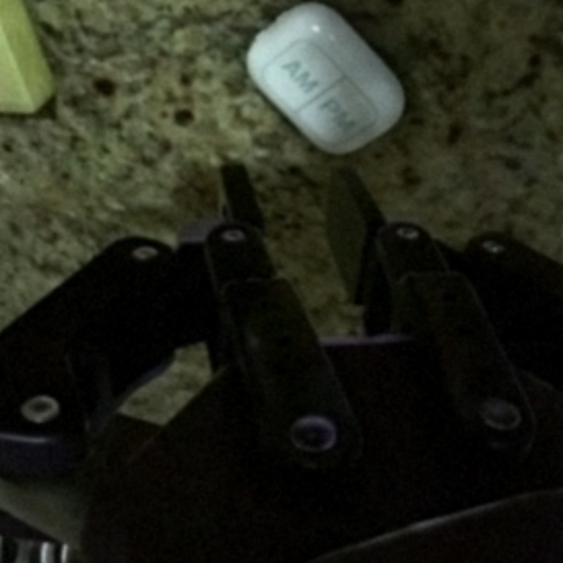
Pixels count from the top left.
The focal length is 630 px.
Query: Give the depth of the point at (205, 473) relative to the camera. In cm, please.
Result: 7.8 centimeters.
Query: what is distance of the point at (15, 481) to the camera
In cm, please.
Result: 8.0 centimeters.
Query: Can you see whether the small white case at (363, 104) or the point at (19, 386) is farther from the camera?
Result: The small white case at (363, 104).
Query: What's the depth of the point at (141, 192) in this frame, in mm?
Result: 325 millimeters.
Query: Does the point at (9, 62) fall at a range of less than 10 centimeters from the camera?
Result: Nope.
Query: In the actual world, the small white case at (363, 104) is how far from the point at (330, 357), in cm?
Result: 14.6 centimeters.
